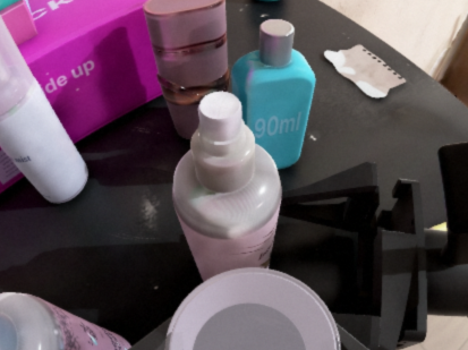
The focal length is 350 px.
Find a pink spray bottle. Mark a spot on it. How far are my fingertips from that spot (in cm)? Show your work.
Where the fingertips would meet: pixel (252, 334), depth ≈ 11.4 cm
Pink spray bottle: pixel (245, 206), depth ≈ 14.2 cm
Forward = object depth − fingertip depth = 14.2 − 11.4 = 2.8 cm
Right of the fingertips ≈ -0.3 cm
Down from the fingertips ≈ -4.5 cm
Distance = √(forward² + right² + down²) = √(2.8² + (-0.3)² + (-4.5)²) = 5.3 cm
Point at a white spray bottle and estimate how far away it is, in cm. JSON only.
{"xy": [16, 135], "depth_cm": 20.1}
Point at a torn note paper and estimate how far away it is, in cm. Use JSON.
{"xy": [359, 69], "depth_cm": 37.2}
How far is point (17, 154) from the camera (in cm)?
21.7
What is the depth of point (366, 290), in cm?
22.2
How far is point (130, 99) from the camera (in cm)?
32.1
